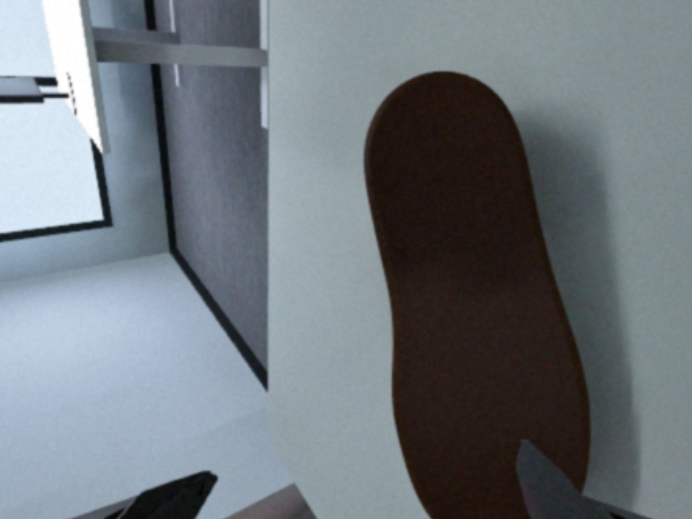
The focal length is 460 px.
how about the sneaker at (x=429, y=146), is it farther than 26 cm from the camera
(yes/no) No
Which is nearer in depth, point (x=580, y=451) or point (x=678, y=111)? point (x=678, y=111)
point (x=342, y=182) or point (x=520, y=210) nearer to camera point (x=520, y=210)
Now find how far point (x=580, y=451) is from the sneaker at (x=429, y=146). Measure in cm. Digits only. 14.8
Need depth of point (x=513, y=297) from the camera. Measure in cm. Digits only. 19.6
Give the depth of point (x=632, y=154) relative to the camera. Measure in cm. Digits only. 18.2
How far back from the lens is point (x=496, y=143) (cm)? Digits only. 18.8
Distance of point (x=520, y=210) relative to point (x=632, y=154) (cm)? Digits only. 4.8
